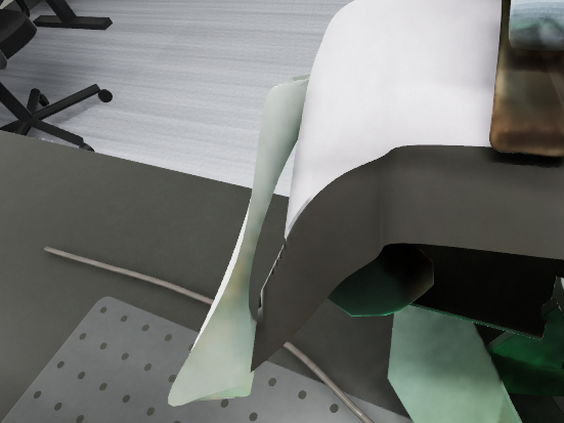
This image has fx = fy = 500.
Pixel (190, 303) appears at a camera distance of 442 millimeters.
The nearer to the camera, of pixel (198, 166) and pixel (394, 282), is pixel (394, 282).
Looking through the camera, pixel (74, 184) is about 611 millimeters away.
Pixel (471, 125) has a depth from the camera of 128 millimeters.
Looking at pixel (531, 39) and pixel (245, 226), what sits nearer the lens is pixel (531, 39).
